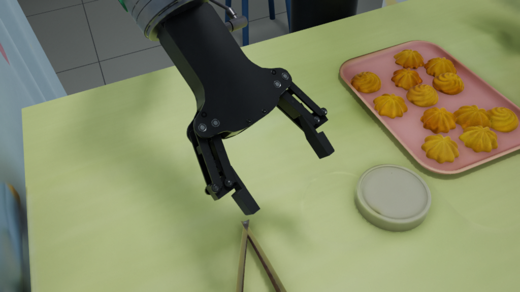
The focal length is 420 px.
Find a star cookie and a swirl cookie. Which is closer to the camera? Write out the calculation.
Star cookie: at (414, 62), depth: about 61.1 cm
Swirl cookie: at (499, 119), depth: about 51.9 cm
Compare the depths: 51.9 < 61.1
Answer: swirl cookie
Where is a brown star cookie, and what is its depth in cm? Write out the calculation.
Position in the image: (444, 124)
Edges: (420, 119), (455, 121)
Size in pixels = sqrt((455 - 420)^2 + (121 - 119)^2) = 35 px
Actual size: about 4.3 cm
Depth = focal length * actual size / size in pixels = 420 * 4.3 / 35 = 51.6 cm
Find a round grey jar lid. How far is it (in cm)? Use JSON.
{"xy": [403, 196], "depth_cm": 44.6}
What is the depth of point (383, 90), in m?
0.585
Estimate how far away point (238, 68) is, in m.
0.310
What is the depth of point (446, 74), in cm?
58.0
